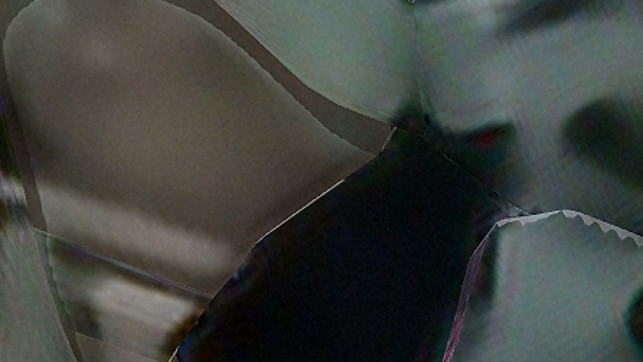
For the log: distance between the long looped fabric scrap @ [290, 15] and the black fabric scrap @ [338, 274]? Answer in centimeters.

4.1 cm.

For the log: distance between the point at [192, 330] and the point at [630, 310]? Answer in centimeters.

6.1 cm.

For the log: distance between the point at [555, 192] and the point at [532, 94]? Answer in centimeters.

1.6 cm.

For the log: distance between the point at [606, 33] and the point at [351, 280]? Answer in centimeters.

5.5 cm.

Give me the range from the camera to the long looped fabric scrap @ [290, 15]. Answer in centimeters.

62.8 cm.

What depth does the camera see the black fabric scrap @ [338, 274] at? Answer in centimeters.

61.2 cm.

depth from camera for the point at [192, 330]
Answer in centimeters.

60.3 cm.

